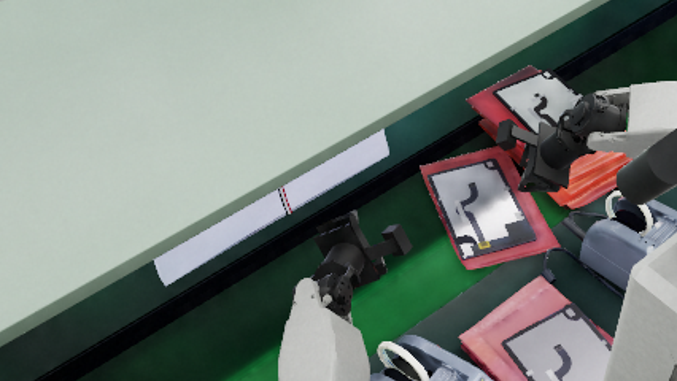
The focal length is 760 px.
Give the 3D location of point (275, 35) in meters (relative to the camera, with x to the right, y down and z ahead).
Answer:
(-0.088, -0.222, 1.110)

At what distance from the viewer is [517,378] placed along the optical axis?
119.5 centimetres

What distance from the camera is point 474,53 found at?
3.362 ft

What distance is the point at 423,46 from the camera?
3.441 feet

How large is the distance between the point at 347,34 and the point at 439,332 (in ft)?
1.800

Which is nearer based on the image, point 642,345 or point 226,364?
point 642,345

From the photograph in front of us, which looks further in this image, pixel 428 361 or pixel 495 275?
pixel 495 275

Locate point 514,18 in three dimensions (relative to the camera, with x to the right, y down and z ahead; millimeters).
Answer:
(251, -246, 1067)

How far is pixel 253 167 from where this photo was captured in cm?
93.1

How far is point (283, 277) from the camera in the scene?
4.763 ft

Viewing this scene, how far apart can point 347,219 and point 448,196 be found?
410 mm

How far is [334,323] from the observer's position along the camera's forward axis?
3.261ft

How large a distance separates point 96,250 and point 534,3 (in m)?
0.681

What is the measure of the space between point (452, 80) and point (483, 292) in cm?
50.3

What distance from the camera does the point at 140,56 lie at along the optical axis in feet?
3.662

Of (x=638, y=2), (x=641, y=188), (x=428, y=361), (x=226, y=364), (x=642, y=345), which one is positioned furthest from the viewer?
(x=638, y=2)

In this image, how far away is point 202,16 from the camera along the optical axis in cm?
116.6
